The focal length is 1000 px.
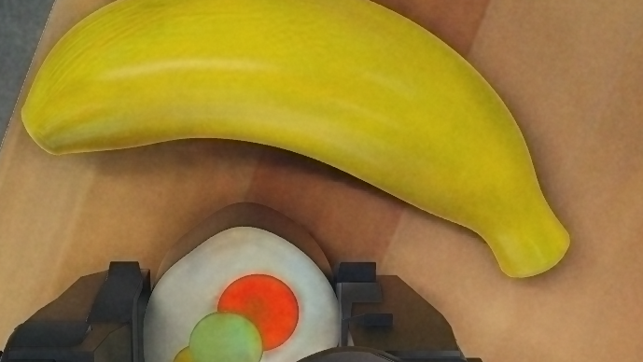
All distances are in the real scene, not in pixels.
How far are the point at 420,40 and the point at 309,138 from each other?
26 millimetres

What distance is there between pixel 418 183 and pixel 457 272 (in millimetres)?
36

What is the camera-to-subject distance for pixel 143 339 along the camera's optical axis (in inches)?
6.98

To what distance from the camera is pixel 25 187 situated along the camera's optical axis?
0.195 meters

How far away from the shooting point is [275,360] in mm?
178

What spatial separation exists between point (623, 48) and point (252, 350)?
9.2 cm

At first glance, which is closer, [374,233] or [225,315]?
[225,315]

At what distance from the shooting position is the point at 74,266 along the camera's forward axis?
199 millimetres

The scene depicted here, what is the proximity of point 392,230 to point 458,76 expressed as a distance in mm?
40

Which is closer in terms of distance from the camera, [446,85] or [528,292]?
[446,85]

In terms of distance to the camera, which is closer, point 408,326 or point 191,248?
point 408,326

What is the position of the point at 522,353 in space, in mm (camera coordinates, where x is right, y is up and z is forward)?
(41, -35, 207)

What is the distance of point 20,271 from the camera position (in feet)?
0.650

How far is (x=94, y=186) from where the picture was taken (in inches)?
7.69

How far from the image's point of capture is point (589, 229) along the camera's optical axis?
0.202 m

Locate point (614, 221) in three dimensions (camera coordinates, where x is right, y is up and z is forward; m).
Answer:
(0.059, -0.008, 0.202)

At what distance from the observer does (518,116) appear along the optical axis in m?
0.197

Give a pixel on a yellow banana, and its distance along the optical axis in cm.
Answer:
(403, 108), 16.6 cm
